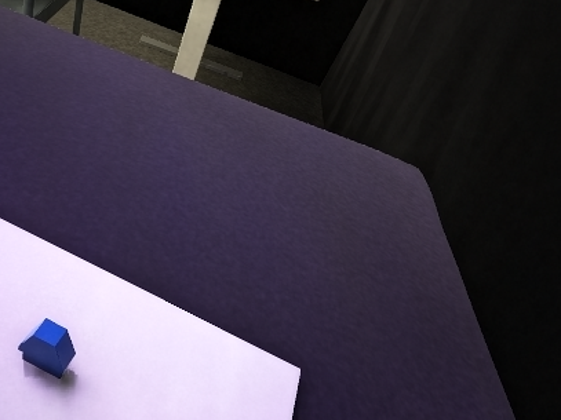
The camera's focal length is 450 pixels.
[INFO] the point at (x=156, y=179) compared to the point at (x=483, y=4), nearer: the point at (x=156, y=179)
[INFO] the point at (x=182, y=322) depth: 22.0 cm
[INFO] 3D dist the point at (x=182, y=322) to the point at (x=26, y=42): 29.6 cm
